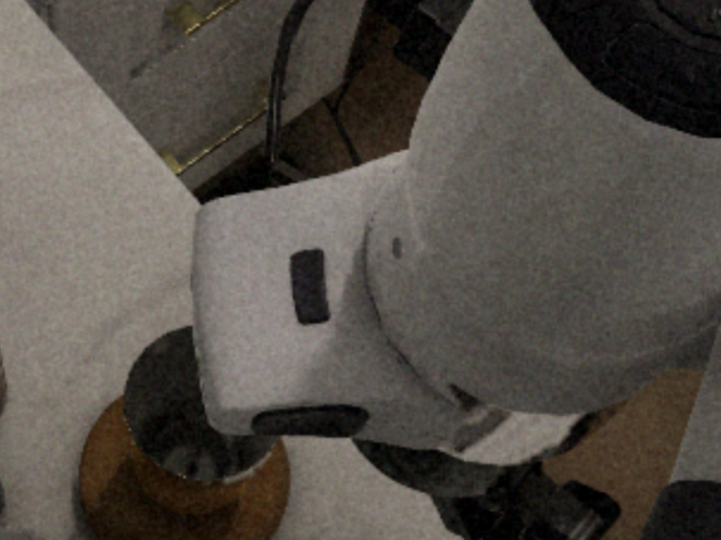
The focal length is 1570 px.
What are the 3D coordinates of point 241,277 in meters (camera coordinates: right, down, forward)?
(-0.032, 0.002, 0.422)

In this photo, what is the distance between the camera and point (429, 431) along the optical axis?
1.372ft

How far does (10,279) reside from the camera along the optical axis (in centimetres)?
76.5

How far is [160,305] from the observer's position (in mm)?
772

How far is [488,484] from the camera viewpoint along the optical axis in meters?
0.479

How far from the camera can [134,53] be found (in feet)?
4.243

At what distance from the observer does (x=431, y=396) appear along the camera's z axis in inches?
15.96

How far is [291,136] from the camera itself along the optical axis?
186.7 cm

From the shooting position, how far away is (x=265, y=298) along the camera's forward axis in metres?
0.419

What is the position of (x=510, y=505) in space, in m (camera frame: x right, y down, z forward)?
(0.049, 0.077, 0.511)

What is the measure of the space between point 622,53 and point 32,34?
57.2 cm

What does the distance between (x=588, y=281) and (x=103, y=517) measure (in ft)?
1.436

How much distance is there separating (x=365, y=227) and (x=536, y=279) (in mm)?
95

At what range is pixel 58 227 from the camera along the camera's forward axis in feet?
2.555

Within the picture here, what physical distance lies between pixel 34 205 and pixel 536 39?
517 millimetres

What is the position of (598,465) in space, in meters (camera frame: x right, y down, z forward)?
(0.269, 0.221, 1.777)

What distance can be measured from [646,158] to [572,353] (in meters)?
0.077
